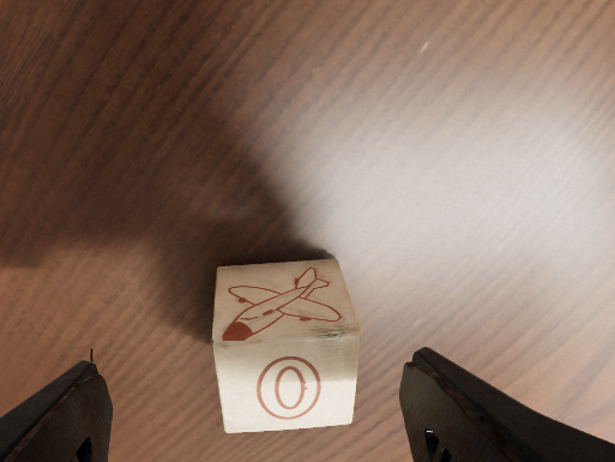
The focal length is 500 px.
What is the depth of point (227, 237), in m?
0.12
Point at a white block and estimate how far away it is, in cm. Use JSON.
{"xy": [267, 377], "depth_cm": 10.1}
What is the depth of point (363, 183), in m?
0.11
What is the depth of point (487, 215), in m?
0.12
